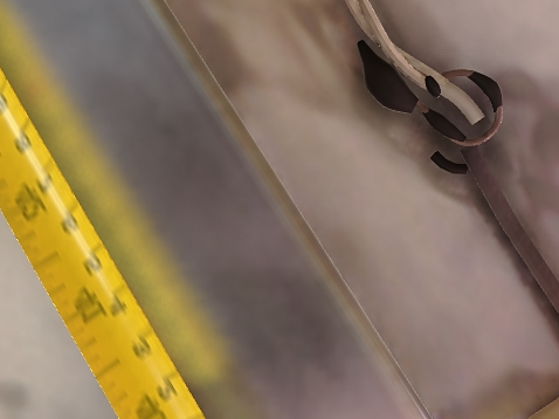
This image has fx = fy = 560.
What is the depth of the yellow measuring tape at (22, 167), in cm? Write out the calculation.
Physical span: about 1.5 cm
Opposite edges: (4, 217), (66, 181)
Span in pixels = sqrt((66 - 4)^2 + (217 - 181)^2) = 72 px
Depth = focal length * physical span / span in pixels = 560 * 1.5 / 72 = 11.7 cm
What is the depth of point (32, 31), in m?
0.14
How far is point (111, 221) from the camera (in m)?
0.13
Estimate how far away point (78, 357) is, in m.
0.20
